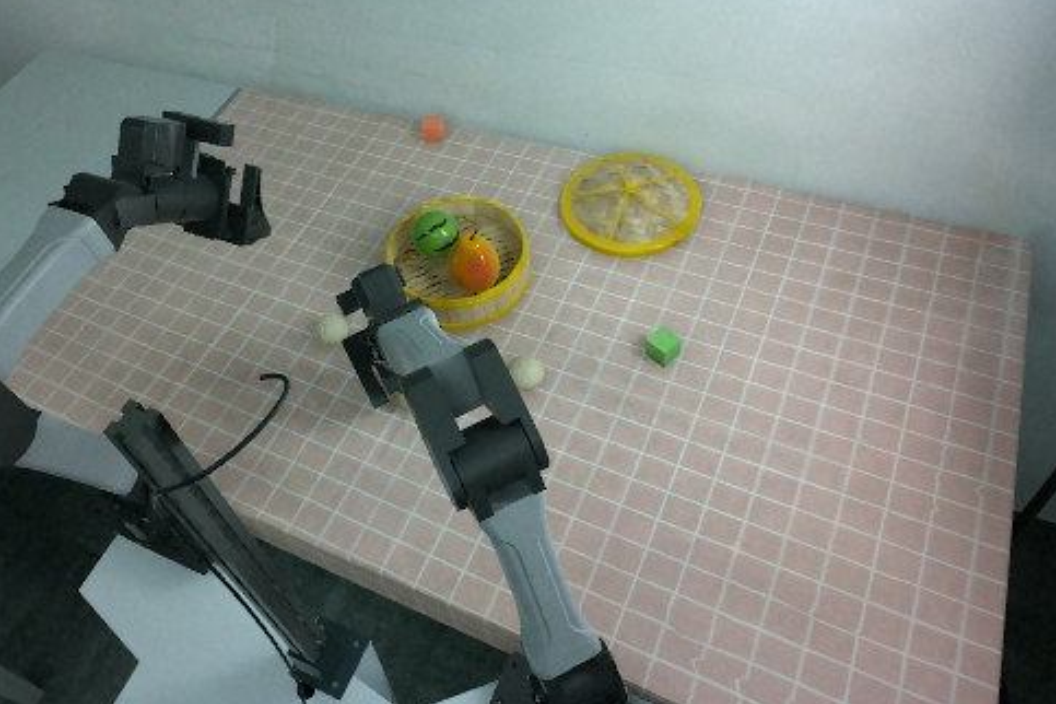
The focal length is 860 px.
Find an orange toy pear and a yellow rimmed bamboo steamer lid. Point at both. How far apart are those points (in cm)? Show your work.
Orange toy pear: at (482, 270), depth ≈ 125.4 cm
Yellow rimmed bamboo steamer lid: at (646, 219), depth ≈ 134.3 cm
Difference across the image ≈ 27.4 cm
Depth difference = 134.3 − 125.4 = 8.9 cm
Distance = √(difference across the image² + depth difference²) = √(27.4² + 8.9²) = 28.8 cm
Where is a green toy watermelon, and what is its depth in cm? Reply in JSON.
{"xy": [429, 226], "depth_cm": 130.5}
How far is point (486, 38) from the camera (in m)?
1.420
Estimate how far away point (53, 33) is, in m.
1.981
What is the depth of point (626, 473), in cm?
110.2
